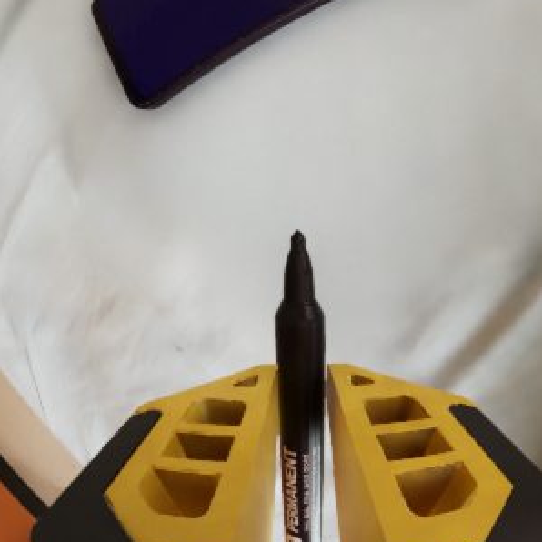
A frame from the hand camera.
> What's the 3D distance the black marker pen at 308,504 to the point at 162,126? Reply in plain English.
In the real scene, the black marker pen at 308,504 and the point at 162,126 are separated by 158 mm, point to point.
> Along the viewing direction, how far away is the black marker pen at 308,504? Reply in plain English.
The black marker pen at 308,504 appears at a camera distance of 92 mm.
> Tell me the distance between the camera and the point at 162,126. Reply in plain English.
From the viewpoint of this photo, the point at 162,126 is 152 mm away.
